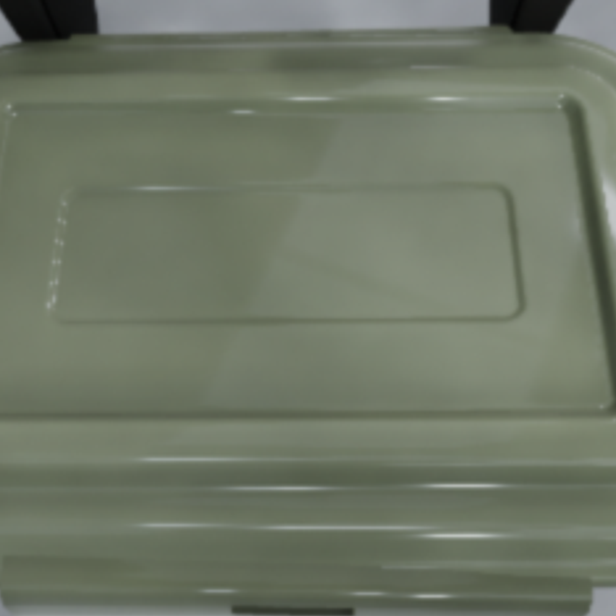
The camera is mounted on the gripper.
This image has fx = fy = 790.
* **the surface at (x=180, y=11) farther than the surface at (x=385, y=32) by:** 7.8 cm.
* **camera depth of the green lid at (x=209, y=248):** 12.8 cm.
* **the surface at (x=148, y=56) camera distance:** 14.8 cm.
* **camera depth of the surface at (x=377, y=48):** 14.9 cm.
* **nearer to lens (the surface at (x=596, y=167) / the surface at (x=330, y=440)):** The surface at (x=330, y=440).
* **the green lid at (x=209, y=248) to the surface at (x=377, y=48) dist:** 5.1 cm.
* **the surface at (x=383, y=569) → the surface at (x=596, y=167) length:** 7.3 cm.
